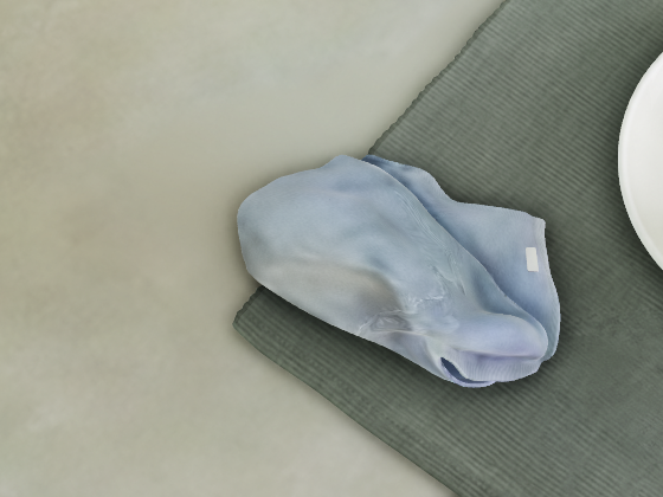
<question>The blue cloth napkin at (471, 264), length end to end in meters? Digits only.</question>
<answer>0.18</answer>
<question>Tell me the distance from the viewpoint to the blue cloth napkin at (471, 264). Answer in meters. Digits only.</question>
<answer>1.37</answer>
